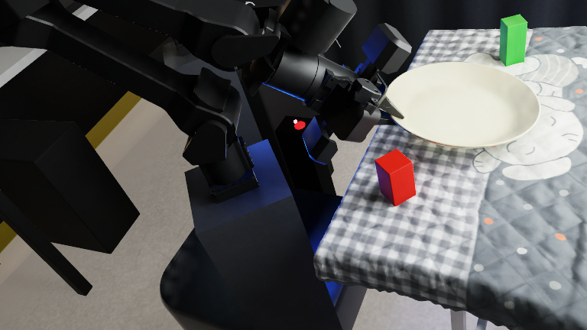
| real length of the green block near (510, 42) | 7 cm. |
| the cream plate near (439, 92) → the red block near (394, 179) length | 21 cm. |
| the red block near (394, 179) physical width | 4 cm. |
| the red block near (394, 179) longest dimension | 7 cm. |
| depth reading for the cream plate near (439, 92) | 69 cm. |
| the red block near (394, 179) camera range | 55 cm. |
